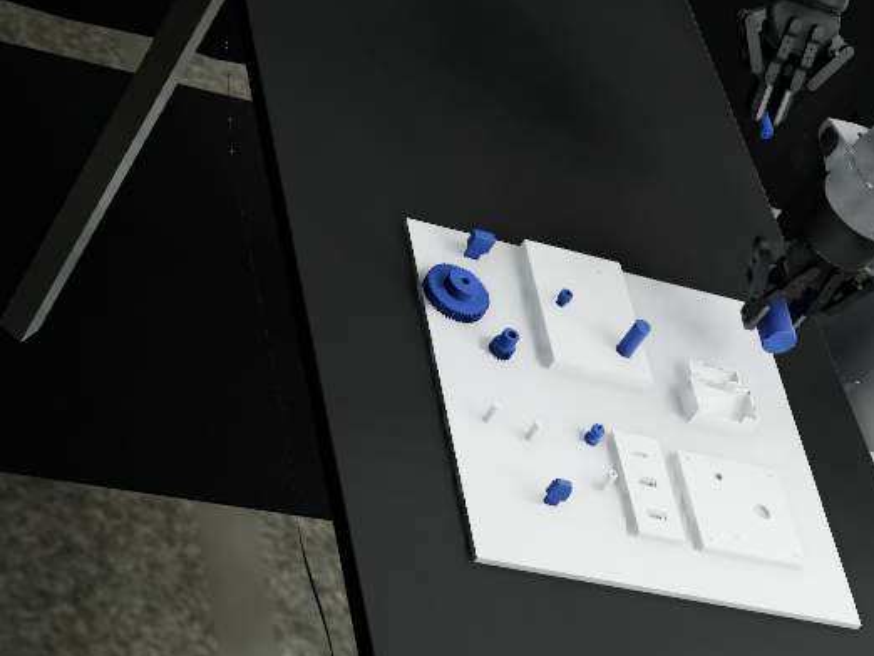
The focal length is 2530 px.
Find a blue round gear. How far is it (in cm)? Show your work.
Pixel: (456, 290)
Opposite edges: (427, 274), (485, 313)
Apparent size = sqrt((485 - 427)^2 + (313 - 274)^2) = 70 px
True size ≈ 6.1 cm
Depth = focal length * true size / apparent size = 2530 * 6.1 / 70 = 220.5 cm
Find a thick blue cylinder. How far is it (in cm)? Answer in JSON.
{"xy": [779, 322], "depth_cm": 233.9}
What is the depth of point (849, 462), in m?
2.382
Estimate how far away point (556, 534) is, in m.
2.092
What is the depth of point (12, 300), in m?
2.971
